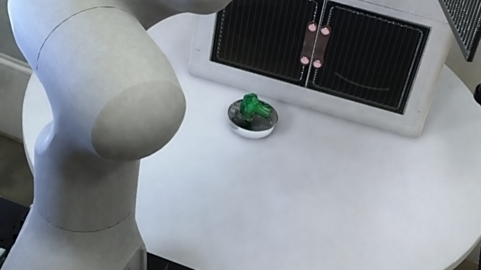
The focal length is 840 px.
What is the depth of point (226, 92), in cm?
165.1
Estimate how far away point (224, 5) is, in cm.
81.3
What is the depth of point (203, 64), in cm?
165.4
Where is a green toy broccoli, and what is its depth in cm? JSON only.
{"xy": [250, 108], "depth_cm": 155.8}
